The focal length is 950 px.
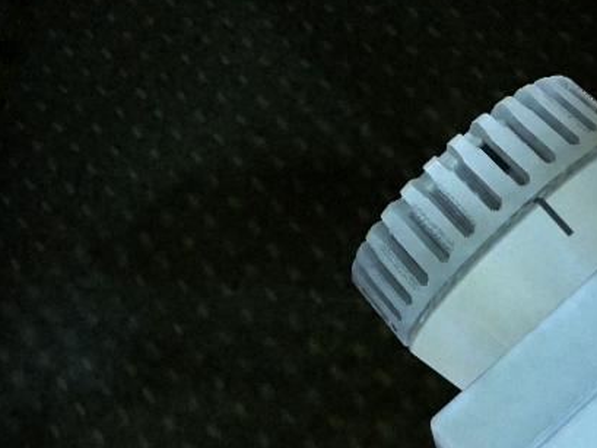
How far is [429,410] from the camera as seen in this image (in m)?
0.722

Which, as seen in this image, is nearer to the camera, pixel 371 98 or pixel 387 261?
pixel 387 261

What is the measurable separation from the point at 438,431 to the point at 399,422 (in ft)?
1.943

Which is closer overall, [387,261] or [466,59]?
[387,261]

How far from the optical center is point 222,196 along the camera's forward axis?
79.6 cm

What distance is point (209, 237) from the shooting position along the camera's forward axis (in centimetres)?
78.8

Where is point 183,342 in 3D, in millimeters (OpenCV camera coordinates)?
(-92, 93, 766)

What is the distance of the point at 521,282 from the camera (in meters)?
0.158

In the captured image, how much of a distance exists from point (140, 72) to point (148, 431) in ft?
1.016

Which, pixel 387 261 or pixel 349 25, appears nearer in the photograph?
pixel 387 261

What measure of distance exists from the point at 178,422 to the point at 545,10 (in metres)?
0.453

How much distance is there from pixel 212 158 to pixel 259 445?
0.782ft

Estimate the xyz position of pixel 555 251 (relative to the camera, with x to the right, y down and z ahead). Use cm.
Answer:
(4.2, 0.4, 15.7)

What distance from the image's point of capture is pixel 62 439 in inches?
29.91

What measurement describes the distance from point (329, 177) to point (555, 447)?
65.3 cm

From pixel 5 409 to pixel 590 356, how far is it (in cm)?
70.0

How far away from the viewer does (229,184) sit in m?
0.798

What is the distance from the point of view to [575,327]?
0.479ft

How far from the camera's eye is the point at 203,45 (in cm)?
84.0

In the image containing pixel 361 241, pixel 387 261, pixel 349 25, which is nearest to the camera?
pixel 387 261

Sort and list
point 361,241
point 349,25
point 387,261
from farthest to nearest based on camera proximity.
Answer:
point 349,25
point 361,241
point 387,261

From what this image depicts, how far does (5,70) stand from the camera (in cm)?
80.5

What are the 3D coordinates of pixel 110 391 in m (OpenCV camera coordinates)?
(-0.149, 0.132, 0.764)
